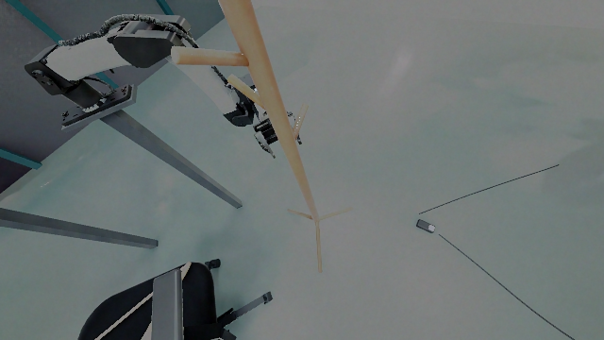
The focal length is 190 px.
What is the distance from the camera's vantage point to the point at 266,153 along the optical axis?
1501 millimetres

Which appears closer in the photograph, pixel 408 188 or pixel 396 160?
pixel 408 188

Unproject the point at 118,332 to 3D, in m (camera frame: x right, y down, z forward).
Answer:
(-0.636, 0.564, 0.660)

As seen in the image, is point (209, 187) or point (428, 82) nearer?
point (209, 187)

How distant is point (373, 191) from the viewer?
3.933 ft

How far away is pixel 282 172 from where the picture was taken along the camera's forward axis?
1.39 m

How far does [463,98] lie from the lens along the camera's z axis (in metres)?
1.41

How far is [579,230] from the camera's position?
92.0cm

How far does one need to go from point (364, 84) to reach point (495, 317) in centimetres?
165.8

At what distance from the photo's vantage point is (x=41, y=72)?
430mm

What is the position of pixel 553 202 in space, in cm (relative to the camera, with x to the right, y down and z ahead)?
(131.5, 17.0, 99.6)

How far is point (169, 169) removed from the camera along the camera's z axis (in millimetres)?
1607

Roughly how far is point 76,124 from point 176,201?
1.02 m

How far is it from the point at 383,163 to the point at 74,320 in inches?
84.40

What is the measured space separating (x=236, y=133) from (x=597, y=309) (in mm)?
2192

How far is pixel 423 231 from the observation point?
1039 millimetres

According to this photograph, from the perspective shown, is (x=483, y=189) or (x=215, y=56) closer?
(x=215, y=56)
